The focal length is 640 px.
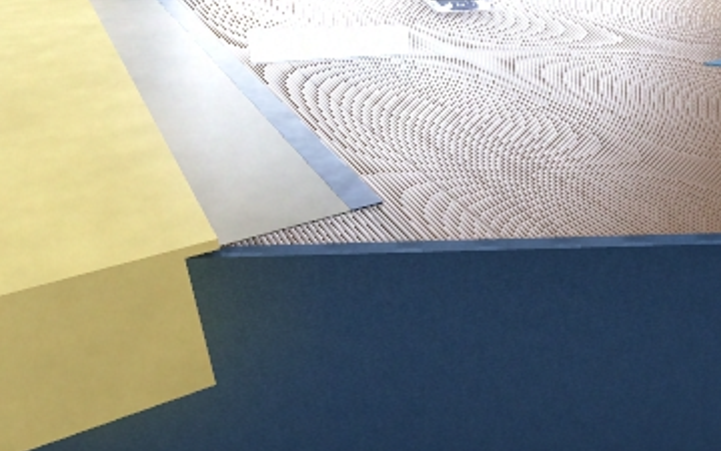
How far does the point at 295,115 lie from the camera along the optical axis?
3.558 feet

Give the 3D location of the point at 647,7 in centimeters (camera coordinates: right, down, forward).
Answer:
(74.0, -56.1, 162.6)

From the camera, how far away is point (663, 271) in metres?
0.730

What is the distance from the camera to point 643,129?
0.982 metres

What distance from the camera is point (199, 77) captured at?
4.132 feet

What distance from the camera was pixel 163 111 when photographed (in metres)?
1.116

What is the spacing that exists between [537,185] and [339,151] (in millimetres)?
295

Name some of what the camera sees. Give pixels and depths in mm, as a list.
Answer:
- white sheet (335,49): 1385 mm

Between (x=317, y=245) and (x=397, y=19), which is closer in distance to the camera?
(x=317, y=245)

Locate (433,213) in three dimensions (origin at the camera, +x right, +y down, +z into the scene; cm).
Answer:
(9.2, -1.4, 79.3)

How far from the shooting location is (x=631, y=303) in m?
0.756

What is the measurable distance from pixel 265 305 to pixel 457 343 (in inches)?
9.51

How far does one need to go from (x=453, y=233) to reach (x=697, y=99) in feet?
2.035

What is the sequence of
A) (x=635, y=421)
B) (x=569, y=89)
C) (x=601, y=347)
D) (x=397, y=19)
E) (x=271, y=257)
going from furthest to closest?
(x=397, y=19) → (x=569, y=89) → (x=635, y=421) → (x=601, y=347) → (x=271, y=257)

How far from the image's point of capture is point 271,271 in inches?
29.35

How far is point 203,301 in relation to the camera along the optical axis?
0.771m

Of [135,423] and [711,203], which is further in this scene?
[135,423]

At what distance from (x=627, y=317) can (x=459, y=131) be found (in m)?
0.392
